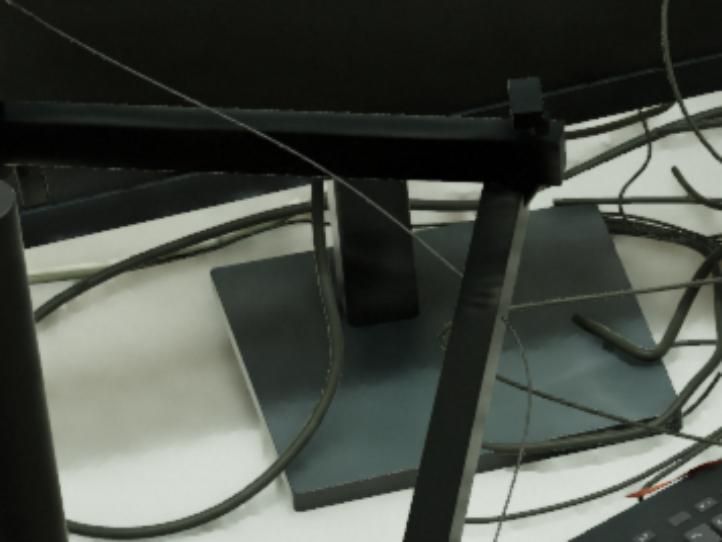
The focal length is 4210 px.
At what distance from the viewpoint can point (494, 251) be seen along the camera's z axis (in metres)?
1.858

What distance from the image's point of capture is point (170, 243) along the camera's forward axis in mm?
2629

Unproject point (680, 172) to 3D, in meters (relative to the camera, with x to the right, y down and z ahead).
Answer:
(0.202, -0.062, 2.670)

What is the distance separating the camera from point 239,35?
2.317 metres

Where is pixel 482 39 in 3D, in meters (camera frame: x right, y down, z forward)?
(0.068, -0.130, 2.360)

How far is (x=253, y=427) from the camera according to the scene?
8.202 feet

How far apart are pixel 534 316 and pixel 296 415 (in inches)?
6.55

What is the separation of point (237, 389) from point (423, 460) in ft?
2.611

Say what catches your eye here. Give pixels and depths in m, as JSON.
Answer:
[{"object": "cable", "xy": [326, 397], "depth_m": 2.433}]

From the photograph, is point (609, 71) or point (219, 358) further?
point (219, 358)

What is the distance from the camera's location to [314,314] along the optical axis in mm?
2565

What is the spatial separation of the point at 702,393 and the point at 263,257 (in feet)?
1.036

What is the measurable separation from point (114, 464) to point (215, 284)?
168 mm

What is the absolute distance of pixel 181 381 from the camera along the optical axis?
8.350 ft

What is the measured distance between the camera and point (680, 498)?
92.91 inches

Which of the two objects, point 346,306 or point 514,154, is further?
point 346,306

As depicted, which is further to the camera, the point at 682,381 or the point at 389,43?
the point at 682,381

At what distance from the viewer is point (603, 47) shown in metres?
2.385
